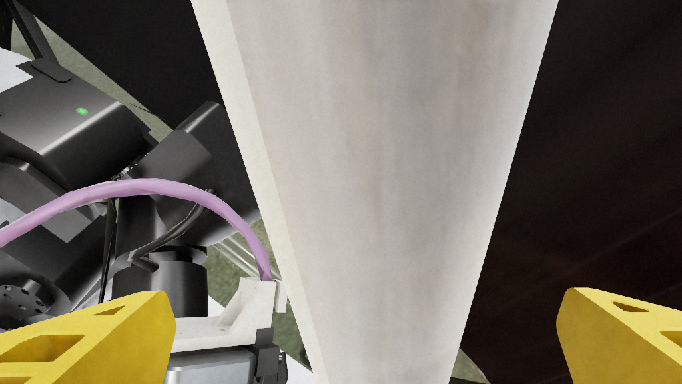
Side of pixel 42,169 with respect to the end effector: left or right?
left
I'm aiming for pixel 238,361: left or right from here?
left
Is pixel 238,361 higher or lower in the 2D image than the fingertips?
lower
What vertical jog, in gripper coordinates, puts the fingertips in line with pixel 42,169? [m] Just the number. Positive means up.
-0.025
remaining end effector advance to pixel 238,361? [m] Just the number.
0.036
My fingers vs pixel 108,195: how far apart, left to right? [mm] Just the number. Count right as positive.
-98
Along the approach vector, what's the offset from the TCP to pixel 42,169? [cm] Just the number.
11.5
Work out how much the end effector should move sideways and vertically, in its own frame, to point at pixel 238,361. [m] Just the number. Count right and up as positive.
[-0.051, -0.075]
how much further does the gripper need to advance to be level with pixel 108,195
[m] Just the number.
0.059
